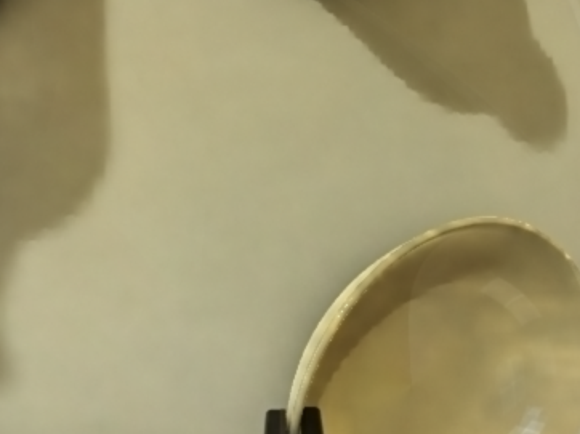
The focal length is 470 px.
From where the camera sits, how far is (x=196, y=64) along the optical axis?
0.19 metres

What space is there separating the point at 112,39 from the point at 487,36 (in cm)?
19.9

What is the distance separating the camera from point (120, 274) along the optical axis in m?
0.17

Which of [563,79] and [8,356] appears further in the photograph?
[563,79]

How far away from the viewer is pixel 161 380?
0.17m

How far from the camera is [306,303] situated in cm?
19.4

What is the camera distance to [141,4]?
0.18 meters

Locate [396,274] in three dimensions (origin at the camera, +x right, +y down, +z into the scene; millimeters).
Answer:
(40, 22, 174)

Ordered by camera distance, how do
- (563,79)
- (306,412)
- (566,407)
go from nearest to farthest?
(306,412) < (566,407) < (563,79)

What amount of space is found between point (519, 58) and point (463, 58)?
47 mm

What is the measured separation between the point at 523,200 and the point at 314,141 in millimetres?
125

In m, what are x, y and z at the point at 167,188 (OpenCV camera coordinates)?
(-0.048, -0.012, 0.180)

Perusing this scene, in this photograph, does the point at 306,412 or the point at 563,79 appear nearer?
the point at 306,412

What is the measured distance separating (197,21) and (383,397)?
17.9cm

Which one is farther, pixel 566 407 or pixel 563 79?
pixel 563 79

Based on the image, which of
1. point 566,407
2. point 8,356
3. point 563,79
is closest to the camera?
point 8,356

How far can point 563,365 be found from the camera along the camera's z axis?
7.06 inches

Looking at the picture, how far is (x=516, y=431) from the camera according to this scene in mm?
187

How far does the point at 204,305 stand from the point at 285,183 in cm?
6.0

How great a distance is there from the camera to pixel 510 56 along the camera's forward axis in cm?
24.7

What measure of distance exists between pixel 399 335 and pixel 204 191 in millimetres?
99

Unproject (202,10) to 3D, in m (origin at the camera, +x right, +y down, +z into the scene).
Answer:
(-0.038, -0.090, 0.190)

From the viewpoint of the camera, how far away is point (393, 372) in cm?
18.8
